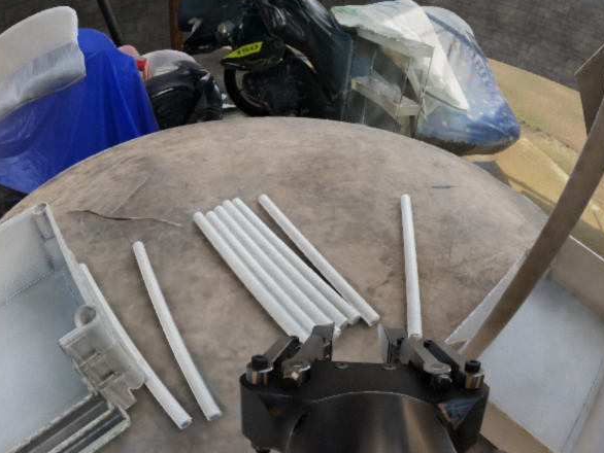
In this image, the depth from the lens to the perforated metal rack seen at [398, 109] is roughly 45.9 inches.
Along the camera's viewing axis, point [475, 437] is 3.9 inches out.
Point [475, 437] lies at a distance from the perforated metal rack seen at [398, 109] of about 47.8 inches.
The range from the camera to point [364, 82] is 56.7 inches.
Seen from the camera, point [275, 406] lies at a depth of 4.0 inches.
